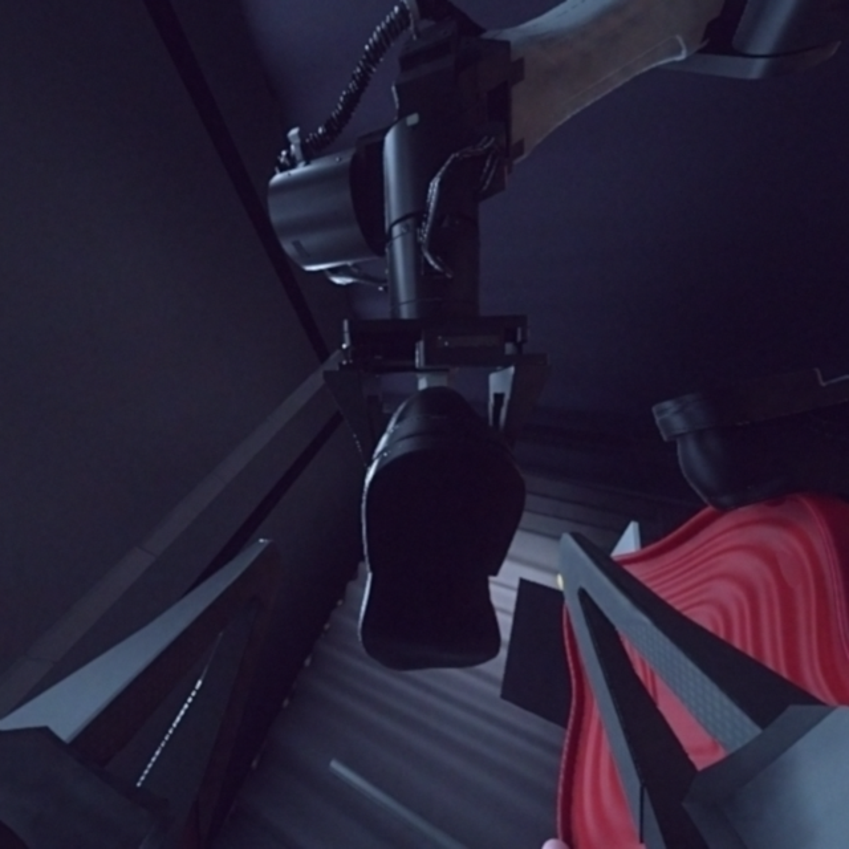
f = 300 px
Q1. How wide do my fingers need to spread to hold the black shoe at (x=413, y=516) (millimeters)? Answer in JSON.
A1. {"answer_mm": 78}

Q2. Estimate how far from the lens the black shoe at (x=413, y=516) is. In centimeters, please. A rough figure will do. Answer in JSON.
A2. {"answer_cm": 15}

